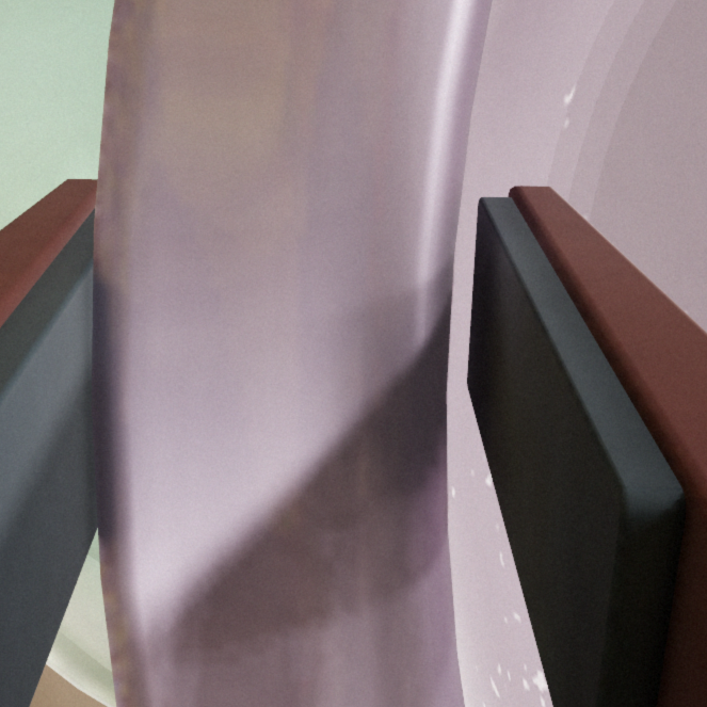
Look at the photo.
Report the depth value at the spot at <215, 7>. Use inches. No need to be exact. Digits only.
3
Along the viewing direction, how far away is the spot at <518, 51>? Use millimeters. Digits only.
206
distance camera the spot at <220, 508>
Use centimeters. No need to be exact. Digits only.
8
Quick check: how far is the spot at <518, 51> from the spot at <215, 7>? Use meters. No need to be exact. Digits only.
0.14
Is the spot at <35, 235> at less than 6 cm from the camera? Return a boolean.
False
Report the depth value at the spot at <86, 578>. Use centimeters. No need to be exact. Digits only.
27
